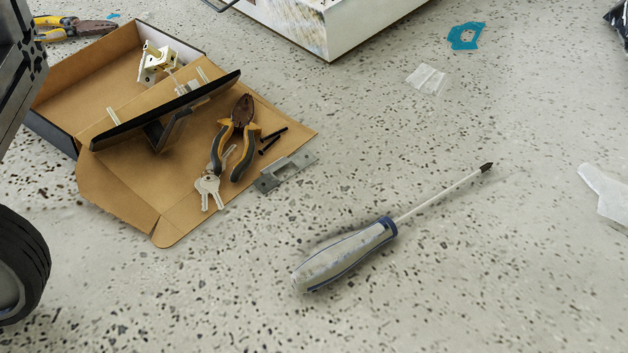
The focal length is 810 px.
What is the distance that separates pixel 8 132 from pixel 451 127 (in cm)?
49.2

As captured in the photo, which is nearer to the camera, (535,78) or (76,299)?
(76,299)

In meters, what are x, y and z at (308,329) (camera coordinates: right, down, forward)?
(-0.005, 0.137, 0.724)

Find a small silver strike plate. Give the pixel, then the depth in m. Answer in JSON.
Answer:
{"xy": [299, 163], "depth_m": 0.882}

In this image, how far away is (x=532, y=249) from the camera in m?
0.769

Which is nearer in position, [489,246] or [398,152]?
[489,246]

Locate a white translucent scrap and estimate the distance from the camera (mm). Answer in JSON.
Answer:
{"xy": [610, 208], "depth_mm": 781}

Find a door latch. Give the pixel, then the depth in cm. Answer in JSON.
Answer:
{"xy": [165, 56], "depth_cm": 98.0}

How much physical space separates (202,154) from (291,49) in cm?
22.8

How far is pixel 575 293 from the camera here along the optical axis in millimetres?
727

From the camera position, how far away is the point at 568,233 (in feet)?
2.557

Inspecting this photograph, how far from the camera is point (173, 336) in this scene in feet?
2.401

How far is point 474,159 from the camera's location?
2.850 feet

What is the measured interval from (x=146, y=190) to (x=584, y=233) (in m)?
0.451

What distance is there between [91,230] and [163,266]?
0.329 ft

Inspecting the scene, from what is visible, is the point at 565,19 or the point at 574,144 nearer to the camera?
the point at 574,144

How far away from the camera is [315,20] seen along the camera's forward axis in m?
0.987

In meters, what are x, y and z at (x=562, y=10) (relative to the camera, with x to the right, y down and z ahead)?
(0.328, -0.220, 1.064)

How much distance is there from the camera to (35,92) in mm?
646

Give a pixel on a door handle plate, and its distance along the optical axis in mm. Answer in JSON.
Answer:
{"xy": [123, 133], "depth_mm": 867}

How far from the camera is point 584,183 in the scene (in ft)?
2.713

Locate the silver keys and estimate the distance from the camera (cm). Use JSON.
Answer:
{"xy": [207, 186], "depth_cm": 86.1}
